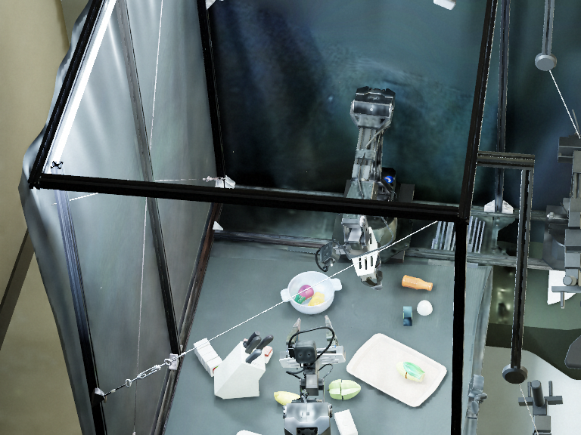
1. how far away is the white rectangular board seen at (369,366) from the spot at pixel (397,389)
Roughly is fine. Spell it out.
Ten centimetres.
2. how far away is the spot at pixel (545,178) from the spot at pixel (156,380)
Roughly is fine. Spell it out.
One hundred nineteen centimetres.
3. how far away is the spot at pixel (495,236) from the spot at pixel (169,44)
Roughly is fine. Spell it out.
One hundred nine centimetres.
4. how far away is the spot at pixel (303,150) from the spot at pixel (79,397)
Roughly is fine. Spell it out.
One hundred thirty-four centimetres.
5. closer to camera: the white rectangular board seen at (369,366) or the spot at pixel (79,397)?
The spot at pixel (79,397).
